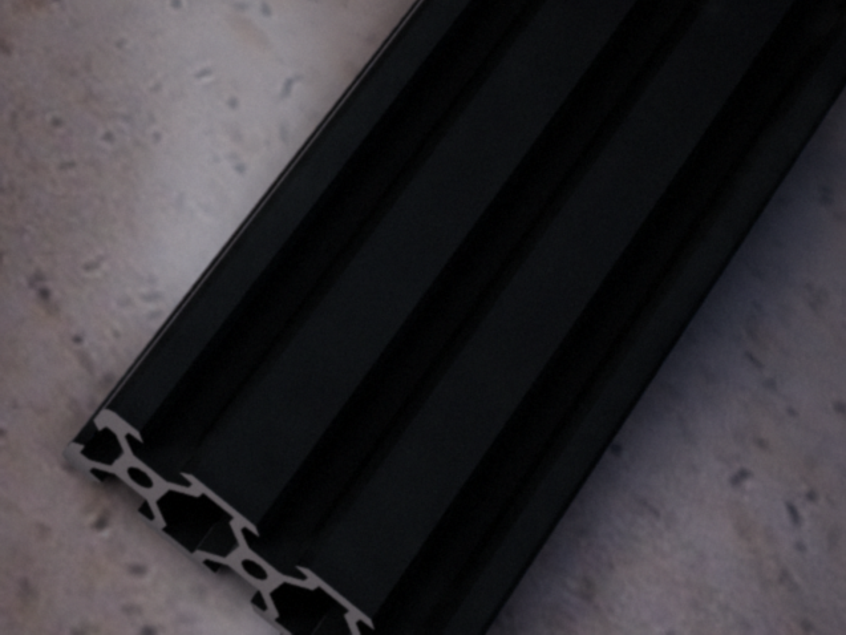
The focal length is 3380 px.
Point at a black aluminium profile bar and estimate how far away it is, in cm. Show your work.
Pixel: (338, 320)
Edge pixels: (335, 102), (665, 359)
Apparent span = √((665 - 335)² + (359 - 102)²) = 418 px
True span ≈ 6.0 cm
Distance = focal length · true span / apparent span = 3380 · 6.0 / 418 = 48.5 cm
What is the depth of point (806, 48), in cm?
53.0
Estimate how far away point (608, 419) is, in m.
0.481
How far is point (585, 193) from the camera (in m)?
0.494
